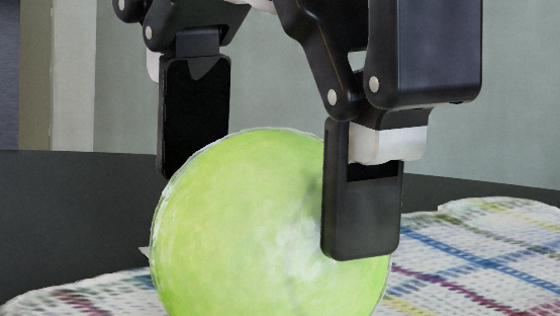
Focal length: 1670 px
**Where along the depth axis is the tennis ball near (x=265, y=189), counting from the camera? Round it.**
18 inches

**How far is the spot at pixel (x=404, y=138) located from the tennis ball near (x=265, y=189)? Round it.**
2 inches

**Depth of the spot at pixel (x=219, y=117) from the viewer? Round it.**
20 inches

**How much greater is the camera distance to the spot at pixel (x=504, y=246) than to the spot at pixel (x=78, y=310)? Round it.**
4 inches

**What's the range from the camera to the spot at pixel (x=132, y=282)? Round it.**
21 inches

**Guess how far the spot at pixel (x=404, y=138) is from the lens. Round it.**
16 inches

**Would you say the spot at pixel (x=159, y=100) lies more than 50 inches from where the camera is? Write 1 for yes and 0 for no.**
0

